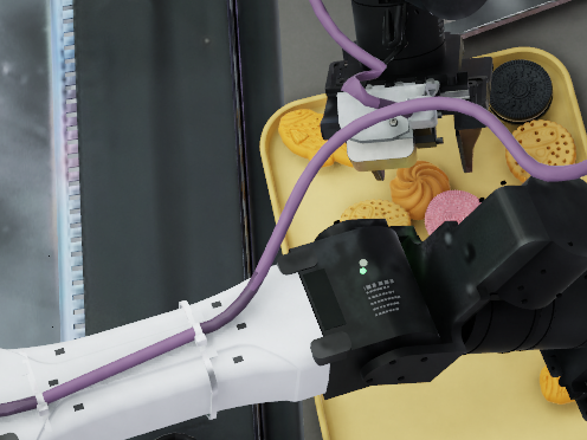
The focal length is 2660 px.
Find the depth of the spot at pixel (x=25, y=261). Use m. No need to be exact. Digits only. 1.9
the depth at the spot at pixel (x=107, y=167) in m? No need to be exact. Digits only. 1.9
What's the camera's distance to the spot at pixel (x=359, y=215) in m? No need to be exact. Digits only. 1.8
